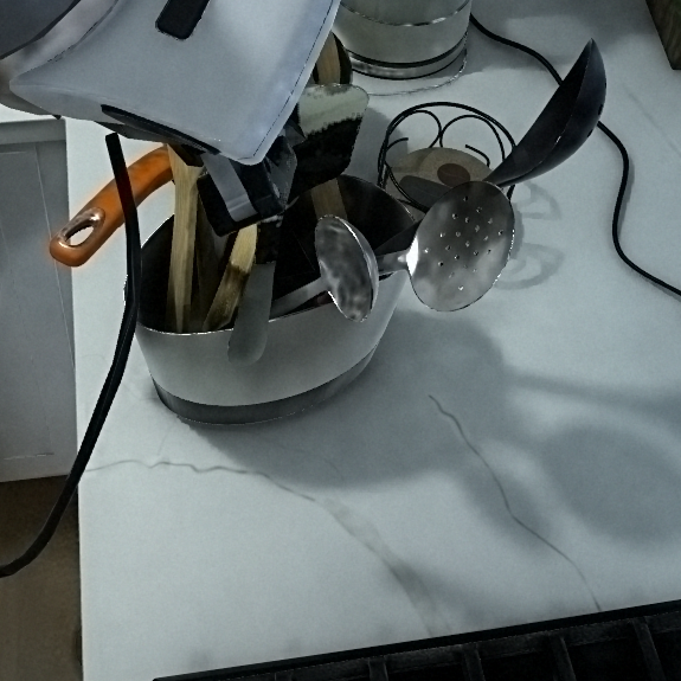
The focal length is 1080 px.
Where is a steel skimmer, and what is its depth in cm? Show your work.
Position in the image: (434, 224)
Opposite edges: (413, 291), (510, 201)
Span in pixels = sqrt((510 - 413)**2 + (291 - 201)**2) = 132 px
True span ~ 8.5 cm
Distance = focal length * true span / span in pixels = 1080 * 8.5 / 132 = 69.5 cm
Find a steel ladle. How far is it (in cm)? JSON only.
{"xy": [335, 259], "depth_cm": 67.8}
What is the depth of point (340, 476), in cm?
78.9
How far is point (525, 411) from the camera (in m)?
0.832
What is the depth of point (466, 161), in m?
0.937
